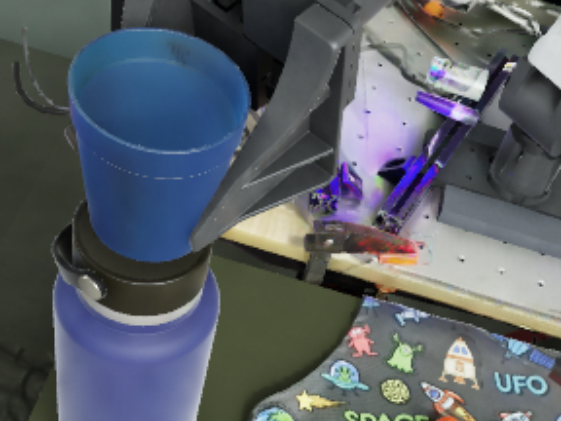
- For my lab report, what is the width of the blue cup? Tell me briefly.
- In reality, the blue cup is 2.6 inches wide.
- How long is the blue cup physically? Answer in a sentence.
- From one end to the other, the blue cup is roughly 4.1 inches.
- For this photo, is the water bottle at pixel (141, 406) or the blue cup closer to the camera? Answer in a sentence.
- Looking at the water bottle at pixel (141, 406) and the blue cup, what sits nearer the lens is the blue cup.
